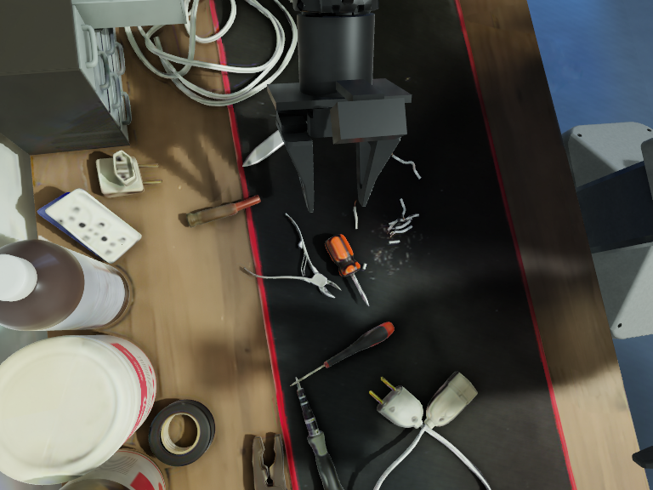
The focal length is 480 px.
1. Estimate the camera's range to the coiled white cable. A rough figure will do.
50cm.
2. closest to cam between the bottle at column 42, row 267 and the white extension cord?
The bottle.
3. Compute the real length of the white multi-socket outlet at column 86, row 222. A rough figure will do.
8cm.
